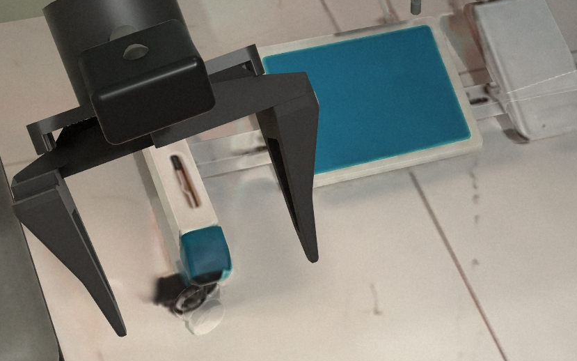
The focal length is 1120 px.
Operator: What is the depth value of the spot at column 230, row 68? Give it in m. Just the number.
Robot: 0.47
Operator: What is the depth value of the spot at column 115, row 319? Give it in m. Just the number.
Robot: 0.49
Operator: What is the depth value of the spot at column 429, row 20? Give it in m. Just the number.
Robot: 1.60
